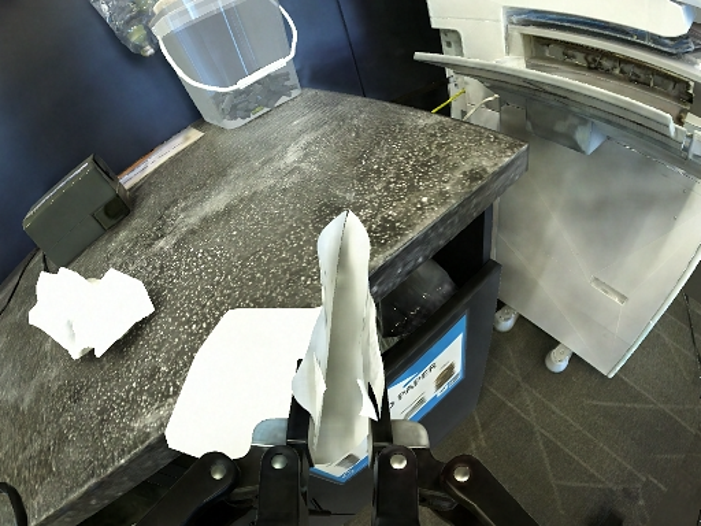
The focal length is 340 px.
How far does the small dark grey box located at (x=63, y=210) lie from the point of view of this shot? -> That's 35.1 centimeters.
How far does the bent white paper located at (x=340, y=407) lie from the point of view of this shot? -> That's 14.5 centimeters.
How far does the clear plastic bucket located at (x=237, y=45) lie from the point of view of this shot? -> That's 41.9 centimeters.
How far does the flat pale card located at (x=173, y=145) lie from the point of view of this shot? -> That's 56.4 centimeters.
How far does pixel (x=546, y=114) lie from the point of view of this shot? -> That's 43.6 centimeters.
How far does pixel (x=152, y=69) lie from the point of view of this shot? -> That's 52.6 centimeters.
